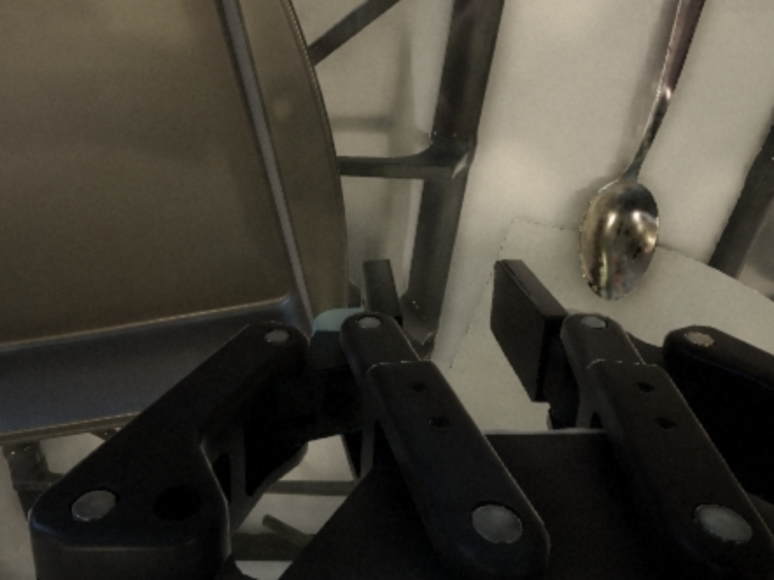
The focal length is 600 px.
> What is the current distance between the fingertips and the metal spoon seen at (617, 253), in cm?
18.8 centimetres
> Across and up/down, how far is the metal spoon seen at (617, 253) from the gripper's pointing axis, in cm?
right: 11.9 centimetres, then down: 4.2 centimetres
